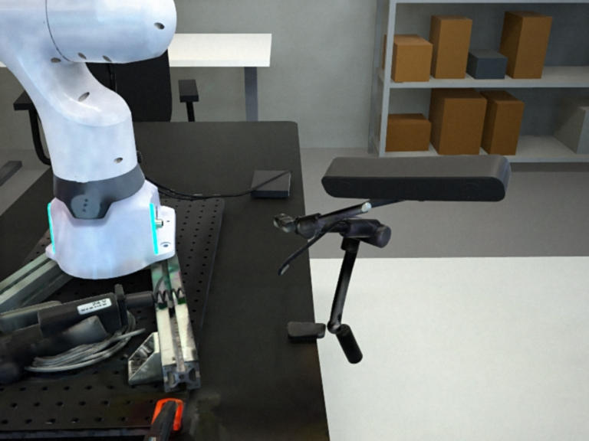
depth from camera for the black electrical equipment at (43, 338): 0.68 meters
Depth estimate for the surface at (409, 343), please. 1.99 meters
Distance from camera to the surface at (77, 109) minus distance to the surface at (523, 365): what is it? -1.17 meters
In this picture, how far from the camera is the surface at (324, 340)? 2.00 meters
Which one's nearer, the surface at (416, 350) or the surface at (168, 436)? the surface at (168, 436)
